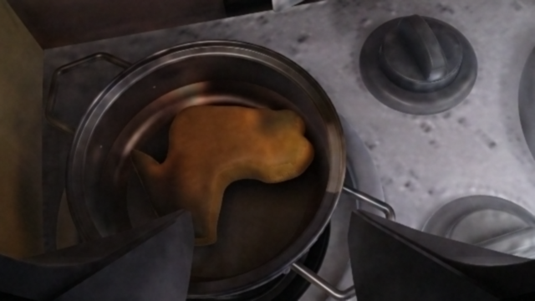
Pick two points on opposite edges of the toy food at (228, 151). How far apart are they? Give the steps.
Physical size ~ 5.9 cm
Edges: (154, 211), (282, 109)
Size in the image = sqrt((282 - 154)**2 + (211 - 109)**2) = 164 px
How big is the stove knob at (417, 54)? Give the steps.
Physical size ~ 3.6 cm
Edges: (382, 41), (458, 70)
Size in the image = sqrt((458 - 382)**2 + (70 - 41)**2) = 81 px
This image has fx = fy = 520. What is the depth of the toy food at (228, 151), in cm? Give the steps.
Depth = focal length * physical size / size in the image = 520 * 5.9 / 164 = 18.7 cm
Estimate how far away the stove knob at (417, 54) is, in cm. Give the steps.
Depth = focal length * physical size / size in the image = 520 * 3.6 / 81 = 23.1 cm
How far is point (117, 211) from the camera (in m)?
0.203
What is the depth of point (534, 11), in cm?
25.6
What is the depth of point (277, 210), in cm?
20.0
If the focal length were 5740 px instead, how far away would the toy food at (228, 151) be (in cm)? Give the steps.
Depth = focal length * physical size / size in the image = 5740 * 5.9 / 164 = 206.5 cm
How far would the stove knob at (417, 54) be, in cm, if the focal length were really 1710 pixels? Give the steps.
Depth = focal length * physical size / size in the image = 1710 * 3.6 / 81 = 76.0 cm
